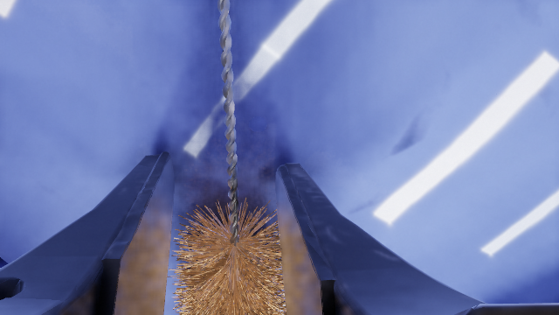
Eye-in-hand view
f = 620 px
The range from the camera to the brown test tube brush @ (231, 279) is 14.3 cm.
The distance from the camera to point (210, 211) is 15.5 cm.
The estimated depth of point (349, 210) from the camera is 16.3 cm.
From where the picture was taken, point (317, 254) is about 9.4 cm away.
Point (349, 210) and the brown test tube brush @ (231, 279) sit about 3.8 cm from each other.
